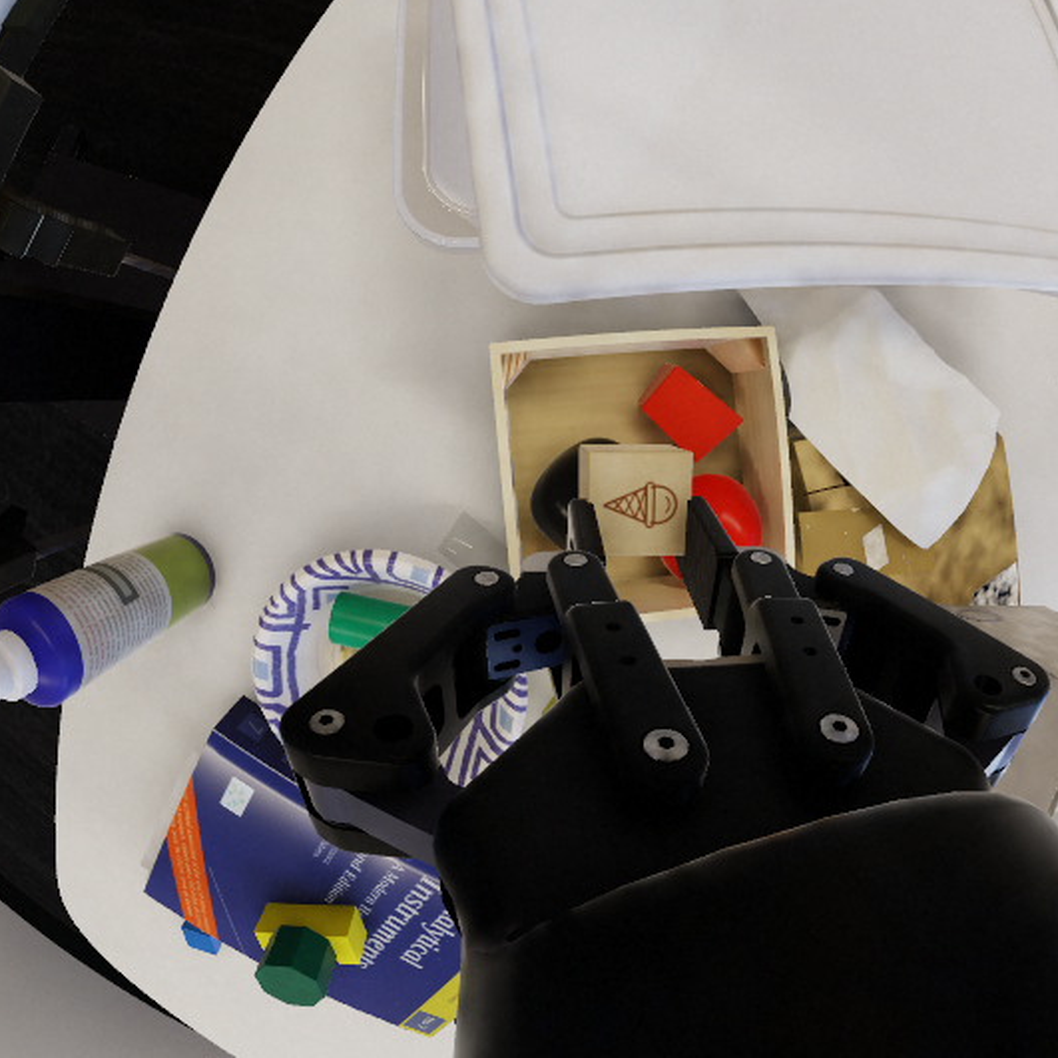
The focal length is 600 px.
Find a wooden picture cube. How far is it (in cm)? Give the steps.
Location: (624, 507)
Endpoints: (636, 444), (636, 555)
Size in pixels = 555 − 444 = 111 px
Actual size ≈ 3.1 cm
Depth = focal length × actual size / size in pixels = 600 × 3.1 / 111 = 16.8 cm
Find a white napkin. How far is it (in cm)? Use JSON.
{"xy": [931, 425], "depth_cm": 24.7}
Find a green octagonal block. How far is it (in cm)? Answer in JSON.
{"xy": [311, 957], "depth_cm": 24.8}
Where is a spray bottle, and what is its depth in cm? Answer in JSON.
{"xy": [88, 600], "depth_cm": 20.9}
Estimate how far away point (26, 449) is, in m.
1.079
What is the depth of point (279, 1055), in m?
0.396
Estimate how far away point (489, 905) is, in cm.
5.5
